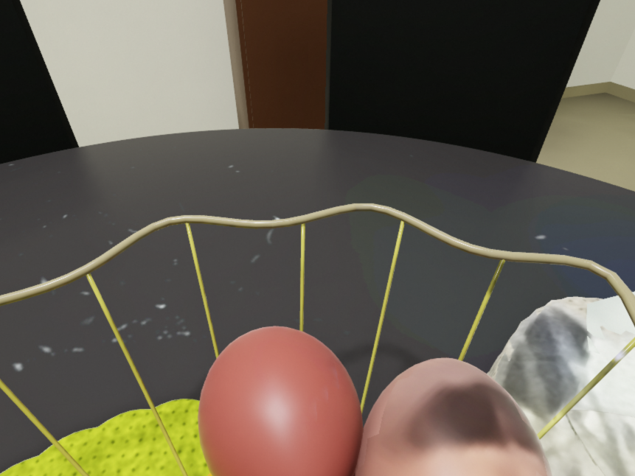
Q1. Where along the depth axis is pixel x=54, y=393, counting from the camera? Answer in a sentence.
A1. From where the picture was taken, pixel x=54, y=393 is about 23.1 centimeters away.

Q2. From where this photo was taken, how far away is pixel x=611, y=211? Tell me briefly.
A2. Measured from the camera, pixel x=611, y=211 is 39.5 centimeters away.

Q3. camera to pixel x=564, y=243 distance pls
Tell me briefly.
A3. Pixel x=564, y=243 is at a depth of 35.4 centimeters.

Q4. Is the camera more than 26 centimeters away from pixel x=554, y=245? True or false?
A4. true

Q5. From this vantage point, how far off is pixel x=397, y=225? Tell me briefly.
A5. The scene depth at pixel x=397, y=225 is 37.4 centimeters.

Q6. What distance is pixel x=46, y=176 from the camera at? Tell me briefly.
A6. The scene depth at pixel x=46, y=176 is 44.7 centimeters.

Q7. How far is pixel x=54, y=393 to pixel x=564, y=243? Tell me briefly.
A7. The distance from pixel x=54, y=393 to pixel x=564, y=243 is 41.1 centimeters.

